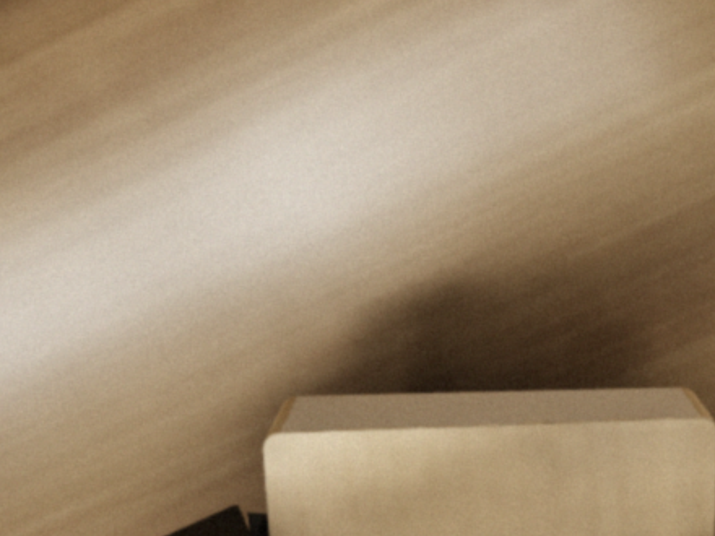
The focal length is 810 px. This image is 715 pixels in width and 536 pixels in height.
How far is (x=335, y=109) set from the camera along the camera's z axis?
0.100 metres

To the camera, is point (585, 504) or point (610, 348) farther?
point (610, 348)

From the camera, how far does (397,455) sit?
0.079m

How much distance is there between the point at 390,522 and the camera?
8.1cm

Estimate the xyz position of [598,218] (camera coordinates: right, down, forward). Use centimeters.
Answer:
(3.1, -0.6, 10.0)

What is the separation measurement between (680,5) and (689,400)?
1.85 inches

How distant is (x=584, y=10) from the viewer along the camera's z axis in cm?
9.3

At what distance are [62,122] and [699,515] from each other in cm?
8.6

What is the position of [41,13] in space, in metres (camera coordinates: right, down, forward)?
(-0.038, -0.031, 0.102)

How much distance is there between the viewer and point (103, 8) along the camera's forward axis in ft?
0.331

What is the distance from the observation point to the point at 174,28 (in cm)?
10.0

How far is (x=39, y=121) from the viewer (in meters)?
0.106

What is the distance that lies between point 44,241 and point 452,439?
62 mm

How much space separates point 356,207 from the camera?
0.103 meters

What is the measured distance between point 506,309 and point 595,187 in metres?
0.020

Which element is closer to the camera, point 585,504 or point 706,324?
point 585,504

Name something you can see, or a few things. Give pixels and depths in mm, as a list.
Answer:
- square wooden plate (366,483): 80 mm
